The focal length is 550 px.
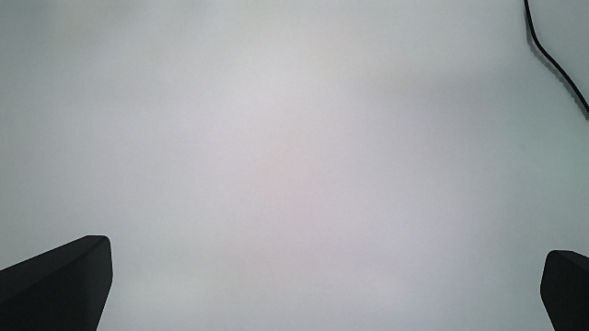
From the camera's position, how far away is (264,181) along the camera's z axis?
384mm

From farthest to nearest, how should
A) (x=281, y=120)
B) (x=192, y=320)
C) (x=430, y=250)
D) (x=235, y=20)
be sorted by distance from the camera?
(x=235, y=20) → (x=281, y=120) → (x=430, y=250) → (x=192, y=320)

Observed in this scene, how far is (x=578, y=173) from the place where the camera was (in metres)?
0.41

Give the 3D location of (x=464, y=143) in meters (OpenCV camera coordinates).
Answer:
(0.128, -0.016, 0.414)

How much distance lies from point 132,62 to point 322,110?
0.15 m

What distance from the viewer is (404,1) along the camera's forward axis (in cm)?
46.3

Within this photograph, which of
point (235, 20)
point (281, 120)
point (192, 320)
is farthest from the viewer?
point (235, 20)

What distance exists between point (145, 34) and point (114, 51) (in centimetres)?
2.7

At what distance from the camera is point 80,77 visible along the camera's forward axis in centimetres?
39.9

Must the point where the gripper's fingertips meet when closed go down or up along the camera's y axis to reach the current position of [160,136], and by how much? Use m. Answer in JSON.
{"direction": "up", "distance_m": 0.041}

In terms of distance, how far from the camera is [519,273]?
14.90 inches

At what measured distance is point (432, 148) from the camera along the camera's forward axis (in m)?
0.41

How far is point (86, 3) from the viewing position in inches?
16.74

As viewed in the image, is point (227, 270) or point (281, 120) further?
point (281, 120)

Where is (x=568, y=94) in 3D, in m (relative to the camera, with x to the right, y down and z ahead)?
(0.221, -0.058, 0.444)

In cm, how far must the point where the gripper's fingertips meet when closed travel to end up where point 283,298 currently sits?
25.2

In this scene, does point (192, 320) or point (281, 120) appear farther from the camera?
point (281, 120)

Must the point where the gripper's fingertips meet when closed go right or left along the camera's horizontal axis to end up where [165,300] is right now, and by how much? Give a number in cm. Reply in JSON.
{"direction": "left", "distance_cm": 8.8}

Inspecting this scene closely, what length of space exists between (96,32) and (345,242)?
0.24 meters

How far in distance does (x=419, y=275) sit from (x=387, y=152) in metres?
0.09

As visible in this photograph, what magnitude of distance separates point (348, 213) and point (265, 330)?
0.10m

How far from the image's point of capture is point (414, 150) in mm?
407

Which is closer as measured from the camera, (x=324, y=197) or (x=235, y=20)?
(x=324, y=197)

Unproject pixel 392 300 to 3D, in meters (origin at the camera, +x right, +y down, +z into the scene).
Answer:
(0.064, 0.089, 0.361)

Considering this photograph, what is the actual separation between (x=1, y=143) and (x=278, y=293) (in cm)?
21.3

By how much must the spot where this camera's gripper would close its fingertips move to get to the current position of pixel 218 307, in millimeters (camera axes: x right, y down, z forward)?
(-55, 69, 236)

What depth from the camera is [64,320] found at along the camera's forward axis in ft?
0.29
